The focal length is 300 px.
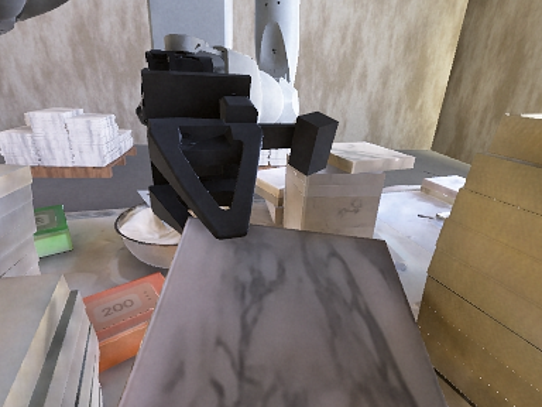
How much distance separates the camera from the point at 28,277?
0.163 meters

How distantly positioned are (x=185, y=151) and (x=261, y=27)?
26.91 inches

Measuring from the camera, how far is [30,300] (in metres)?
0.147

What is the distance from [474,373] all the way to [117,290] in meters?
0.272

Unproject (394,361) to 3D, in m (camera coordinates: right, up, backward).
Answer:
(0.042, -0.054, -0.104)

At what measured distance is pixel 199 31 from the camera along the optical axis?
722 millimetres

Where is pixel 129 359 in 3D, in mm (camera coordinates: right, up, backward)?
(-114, -126, -243)

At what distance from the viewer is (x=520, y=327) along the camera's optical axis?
0.104m

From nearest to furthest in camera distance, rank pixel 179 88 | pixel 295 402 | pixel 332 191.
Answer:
pixel 295 402 < pixel 179 88 < pixel 332 191

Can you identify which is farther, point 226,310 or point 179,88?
point 179,88

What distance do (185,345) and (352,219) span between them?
318mm

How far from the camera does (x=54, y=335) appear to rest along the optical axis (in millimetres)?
146

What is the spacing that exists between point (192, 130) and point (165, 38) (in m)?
0.163

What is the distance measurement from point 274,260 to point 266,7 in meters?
0.771

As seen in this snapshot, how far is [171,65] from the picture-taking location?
0.267 meters

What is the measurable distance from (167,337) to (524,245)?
4.81 inches

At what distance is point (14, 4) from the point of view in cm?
72.6

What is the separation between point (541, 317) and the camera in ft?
0.323

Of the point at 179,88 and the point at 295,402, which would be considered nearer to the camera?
the point at 295,402

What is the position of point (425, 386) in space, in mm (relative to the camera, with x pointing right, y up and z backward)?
(50, -60, -99)

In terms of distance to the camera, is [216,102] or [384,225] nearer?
[216,102]

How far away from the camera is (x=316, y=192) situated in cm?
36.4

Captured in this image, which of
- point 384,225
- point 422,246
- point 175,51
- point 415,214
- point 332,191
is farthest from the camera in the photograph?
point 415,214
